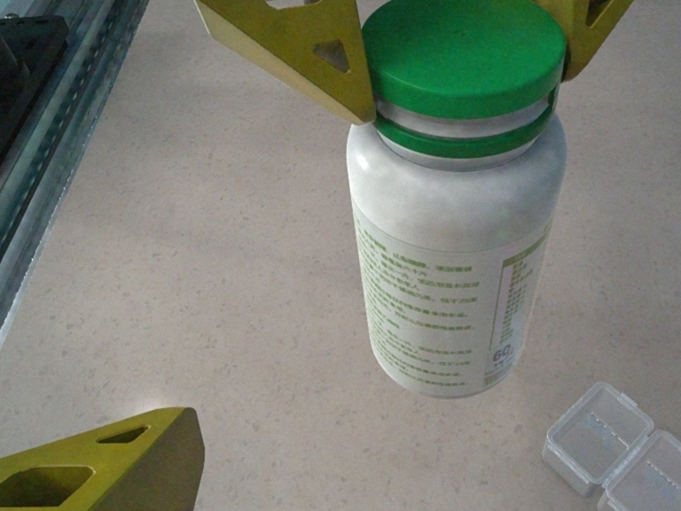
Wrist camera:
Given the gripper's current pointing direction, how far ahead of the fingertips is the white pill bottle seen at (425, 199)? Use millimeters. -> 31 mm.
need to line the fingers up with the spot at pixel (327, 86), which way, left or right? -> Left.
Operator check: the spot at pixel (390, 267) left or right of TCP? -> Left.
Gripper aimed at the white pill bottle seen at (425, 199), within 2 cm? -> Nope.
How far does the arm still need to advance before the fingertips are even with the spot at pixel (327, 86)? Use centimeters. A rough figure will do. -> 3 cm.
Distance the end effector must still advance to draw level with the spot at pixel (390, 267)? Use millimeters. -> 41 mm.
